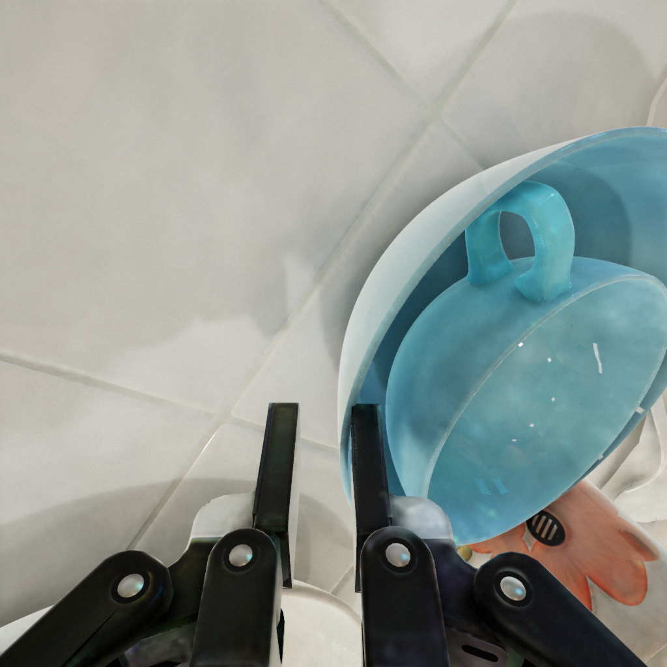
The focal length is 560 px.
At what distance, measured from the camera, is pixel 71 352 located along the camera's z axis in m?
0.145

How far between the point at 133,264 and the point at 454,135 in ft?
0.322

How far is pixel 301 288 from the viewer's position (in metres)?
0.168

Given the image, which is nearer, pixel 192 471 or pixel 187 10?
pixel 187 10

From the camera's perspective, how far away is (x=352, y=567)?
0.865ft

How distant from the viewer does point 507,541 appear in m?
0.218

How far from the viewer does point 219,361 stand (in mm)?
168

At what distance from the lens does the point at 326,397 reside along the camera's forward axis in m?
0.197

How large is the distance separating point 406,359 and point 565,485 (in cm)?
9.0

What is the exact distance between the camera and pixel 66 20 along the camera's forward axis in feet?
0.359

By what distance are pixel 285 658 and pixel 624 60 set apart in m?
0.275

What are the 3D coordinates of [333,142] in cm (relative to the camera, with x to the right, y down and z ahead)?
(0.0, -5.0, 14.9)

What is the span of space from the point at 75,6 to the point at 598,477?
13.72 inches

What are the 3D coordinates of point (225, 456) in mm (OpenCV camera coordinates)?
(-36, 41, 189)

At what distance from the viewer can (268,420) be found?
13.2 cm

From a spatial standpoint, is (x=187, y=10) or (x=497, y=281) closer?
(x=187, y=10)

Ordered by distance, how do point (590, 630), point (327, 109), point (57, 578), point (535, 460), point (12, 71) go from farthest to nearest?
point (535, 460), point (57, 578), point (327, 109), point (12, 71), point (590, 630)
